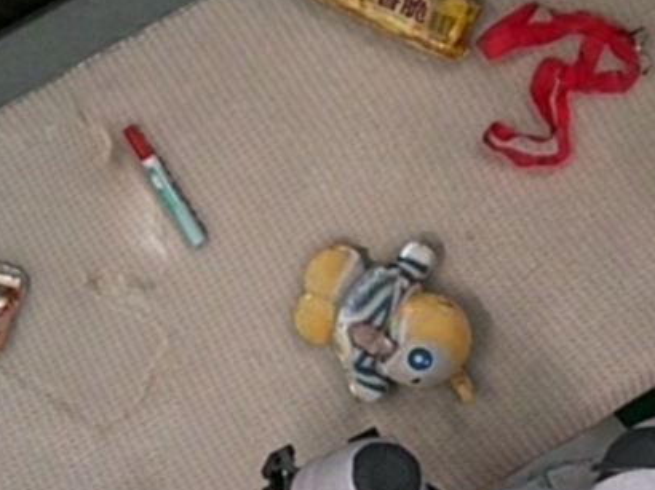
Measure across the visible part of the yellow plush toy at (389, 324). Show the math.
True span: about 18.9 cm
Opposite edges: (297, 328), (467, 321)
Apparent span = sqrt((467 - 297)^2 + (328 - 321)^2) = 170 px
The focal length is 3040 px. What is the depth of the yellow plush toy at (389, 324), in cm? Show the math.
Depth = focal length * true span / apparent span = 3040 * 18.9 / 170 = 338.0 cm
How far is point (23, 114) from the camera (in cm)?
336.8
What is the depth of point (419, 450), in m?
3.325
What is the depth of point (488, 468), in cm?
332.1
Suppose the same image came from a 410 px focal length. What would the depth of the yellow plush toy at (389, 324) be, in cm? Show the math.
Depth = focal length * true span / apparent span = 410 * 18.9 / 170 = 45.6 cm
